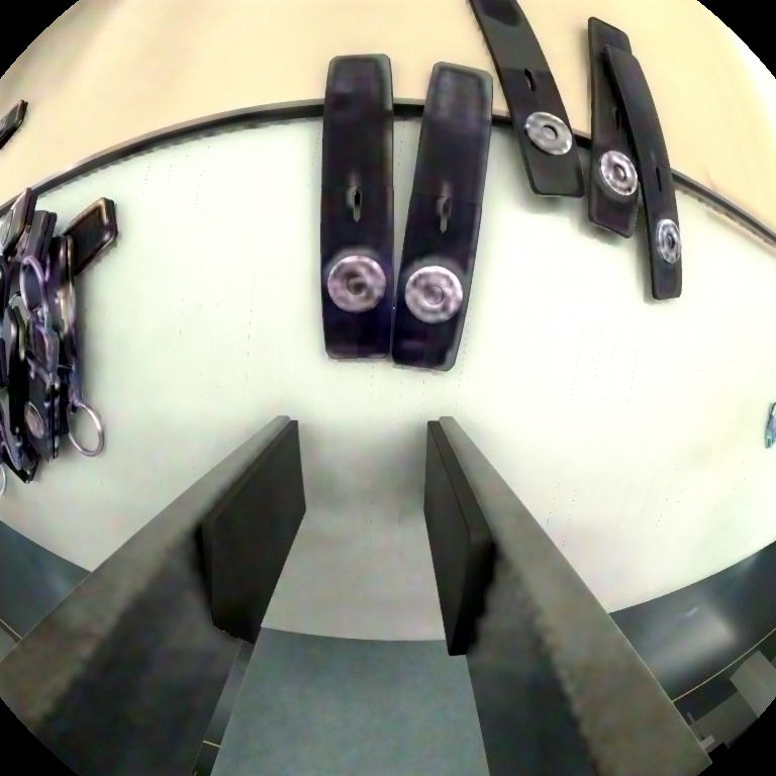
Quick one: in the hand's frame, is the spot at pixel x=225, y=185 up or down from the tool line, and how far? Answer in a sentence.
Aligning the fingers with the spot at pixel x=225, y=185, as seen in the wrist camera, takes a vertical move of 3 inches up.
which way to nudge the arm for the spot at pixel x=195, y=366, left or right
Answer in a sentence.
Aligning the TCP with the spot at pixel x=195, y=366 requires a shift to the left.
Straight-line distance, gripper fingertips to the spot at pixel x=587, y=388? Answer in a sentence.
The spot at pixel x=587, y=388 lies roughly 3 inches from the fingertips.
Horizontal alignment with the spot at pixel x=225, y=185 requires moving which way, left or right? Answer in a sentence.
The side of the gripper that the spot at pixel x=225, y=185 is on is the left.
up/down in my cam frame to face the spot at pixel x=195, y=366
Answer in a sentence.
Seen from the hand camera, aiming at the spot at pixel x=195, y=366 calls for a shift up.
